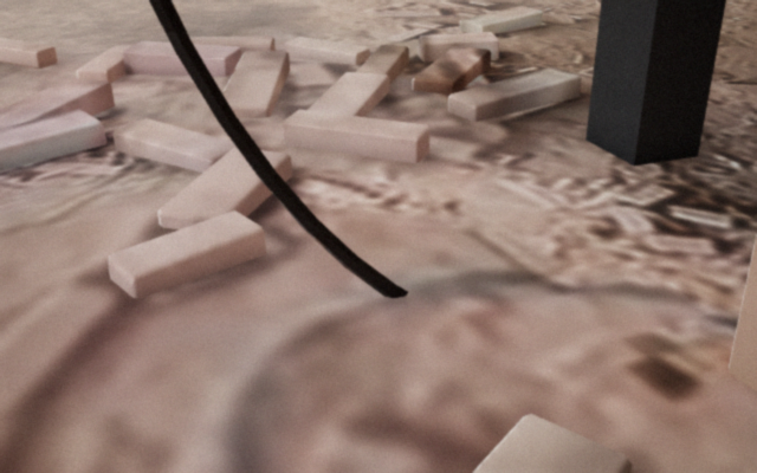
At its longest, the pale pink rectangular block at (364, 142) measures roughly 79 millimetres.
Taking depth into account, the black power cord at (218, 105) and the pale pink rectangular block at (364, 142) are 196 millimetres apart.
